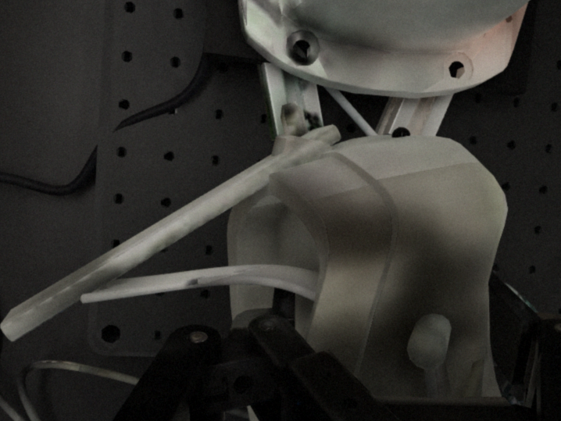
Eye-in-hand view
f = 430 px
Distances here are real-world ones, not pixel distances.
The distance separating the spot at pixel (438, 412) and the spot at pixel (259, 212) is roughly 9.5 centimeters.
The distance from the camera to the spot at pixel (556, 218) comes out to 27.3 centimeters.
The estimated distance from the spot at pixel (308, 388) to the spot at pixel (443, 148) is 7.8 centimeters.
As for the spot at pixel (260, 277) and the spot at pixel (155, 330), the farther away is the spot at pixel (155, 330).
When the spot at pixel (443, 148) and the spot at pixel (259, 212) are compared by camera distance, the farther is the spot at pixel (259, 212).
